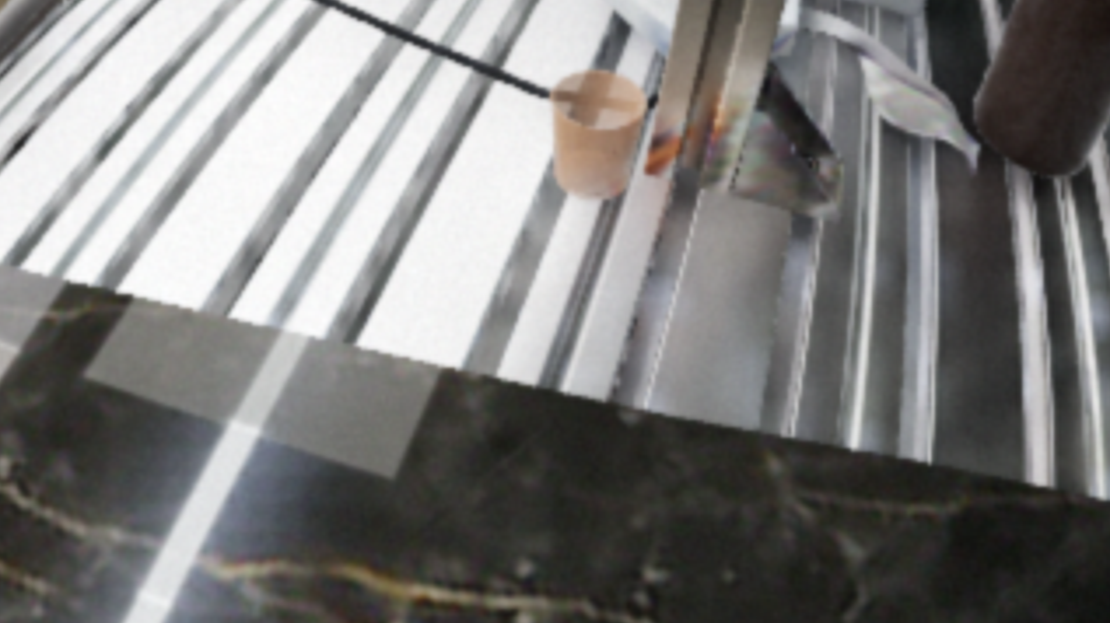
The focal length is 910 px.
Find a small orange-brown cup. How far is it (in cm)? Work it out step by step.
Location: (590, 159)
Edges: (598, 70), (598, 198)
Apparent size = 198 - 70 = 128 px
Actual size ~ 4.0 cm
Depth = focal length * actual size / apparent size = 910 * 4.0 / 128 = 28.4 cm
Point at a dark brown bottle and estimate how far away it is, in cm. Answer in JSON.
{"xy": [1059, 92], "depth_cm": 26.3}
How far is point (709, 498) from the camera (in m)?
0.222
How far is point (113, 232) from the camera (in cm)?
28.1
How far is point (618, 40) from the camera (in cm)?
35.6
